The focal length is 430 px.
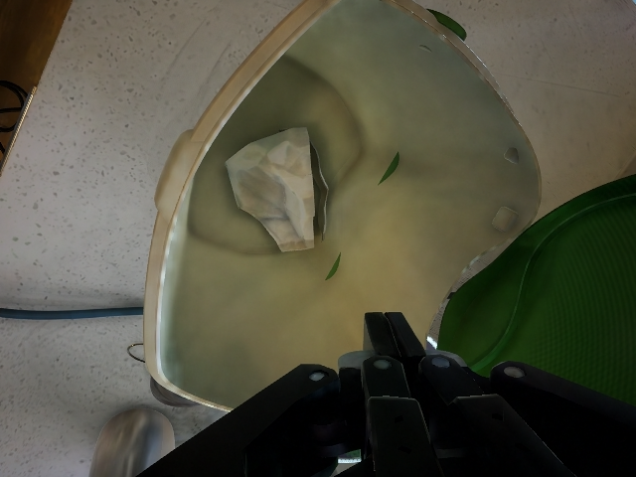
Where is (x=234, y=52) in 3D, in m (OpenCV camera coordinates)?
(-0.076, -0.169, 0.395)

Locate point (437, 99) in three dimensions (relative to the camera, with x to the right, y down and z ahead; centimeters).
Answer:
(7.9, -9.2, 28.8)

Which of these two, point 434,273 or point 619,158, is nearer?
point 434,273

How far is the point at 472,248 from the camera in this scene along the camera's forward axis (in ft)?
0.918

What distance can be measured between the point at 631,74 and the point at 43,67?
1260 mm

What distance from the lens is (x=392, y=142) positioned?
0.397m

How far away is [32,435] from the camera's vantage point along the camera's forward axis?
1.588 feet

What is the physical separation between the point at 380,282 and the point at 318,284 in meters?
0.089

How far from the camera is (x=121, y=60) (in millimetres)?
373

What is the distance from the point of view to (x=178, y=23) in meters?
0.375

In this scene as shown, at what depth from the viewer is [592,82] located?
51.5 centimetres

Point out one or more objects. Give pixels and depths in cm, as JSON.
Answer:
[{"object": "white paper towel", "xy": [266, 169], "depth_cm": 39.5}, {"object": "power cord", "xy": [43, 316], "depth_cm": 41.1}]

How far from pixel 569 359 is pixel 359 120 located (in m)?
0.292

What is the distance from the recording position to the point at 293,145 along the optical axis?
0.394 m

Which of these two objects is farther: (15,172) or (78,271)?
(78,271)

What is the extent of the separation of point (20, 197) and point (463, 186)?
0.381 metres

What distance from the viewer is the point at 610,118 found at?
542mm

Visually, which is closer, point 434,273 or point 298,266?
point 434,273
